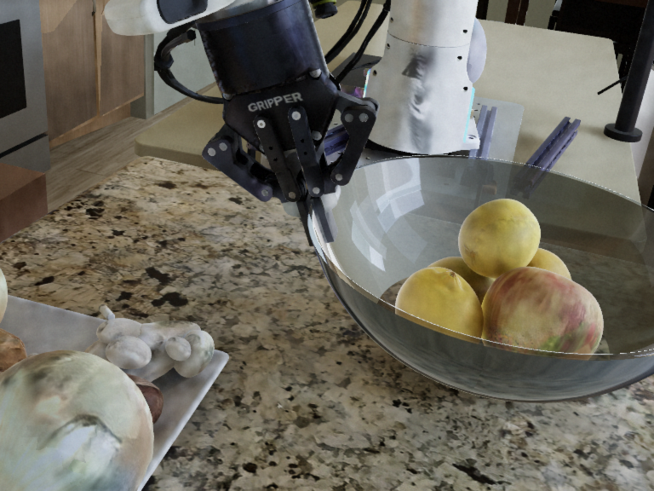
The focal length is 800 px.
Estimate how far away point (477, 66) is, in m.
1.164
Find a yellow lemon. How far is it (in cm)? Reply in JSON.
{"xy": [513, 233], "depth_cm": 56.7}
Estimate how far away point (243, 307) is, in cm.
64.6
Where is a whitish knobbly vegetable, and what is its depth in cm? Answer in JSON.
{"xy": [129, 341], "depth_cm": 49.7}
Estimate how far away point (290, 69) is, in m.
0.512
